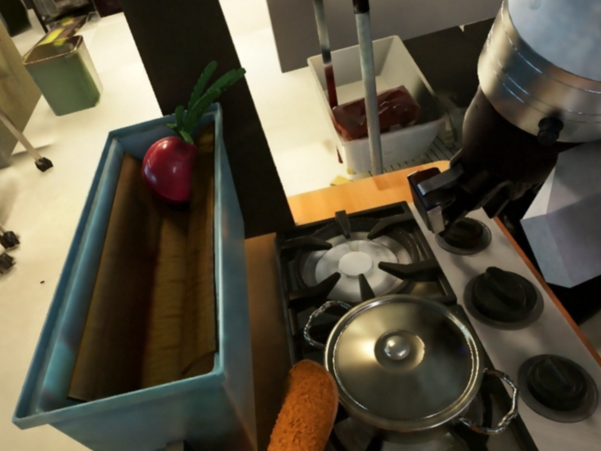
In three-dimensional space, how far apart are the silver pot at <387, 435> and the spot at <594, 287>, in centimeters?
83.3
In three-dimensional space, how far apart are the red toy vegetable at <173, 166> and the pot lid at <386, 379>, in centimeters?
21.5
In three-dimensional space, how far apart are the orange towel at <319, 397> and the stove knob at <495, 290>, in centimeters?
18.7
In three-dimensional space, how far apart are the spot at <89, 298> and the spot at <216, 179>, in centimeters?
11.1
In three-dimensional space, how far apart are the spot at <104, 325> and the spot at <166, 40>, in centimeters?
23.4
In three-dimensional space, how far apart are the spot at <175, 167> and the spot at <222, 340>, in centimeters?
18.2
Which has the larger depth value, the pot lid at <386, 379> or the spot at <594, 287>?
spot at <594, 287>
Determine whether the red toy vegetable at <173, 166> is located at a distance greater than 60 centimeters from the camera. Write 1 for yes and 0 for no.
0
